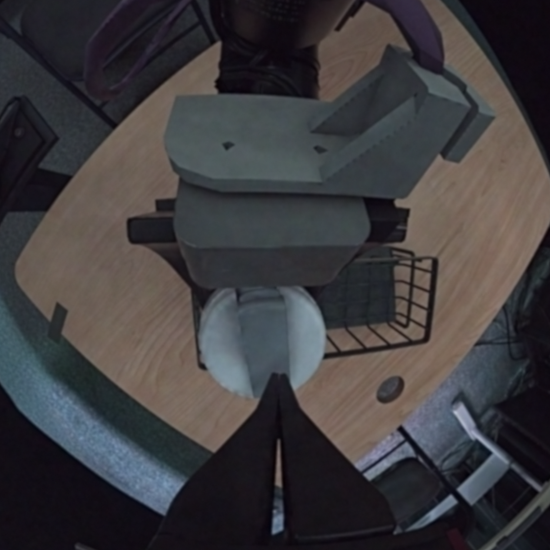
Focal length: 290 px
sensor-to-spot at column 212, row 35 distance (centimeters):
67.9
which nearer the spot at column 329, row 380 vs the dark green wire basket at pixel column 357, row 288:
dark green wire basket at pixel column 357, row 288
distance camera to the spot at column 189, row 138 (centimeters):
5.7
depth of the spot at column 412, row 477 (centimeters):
70.6
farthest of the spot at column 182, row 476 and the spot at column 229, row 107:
spot at column 182, row 476
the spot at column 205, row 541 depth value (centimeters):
3.8
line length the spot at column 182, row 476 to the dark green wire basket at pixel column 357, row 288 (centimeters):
128.2
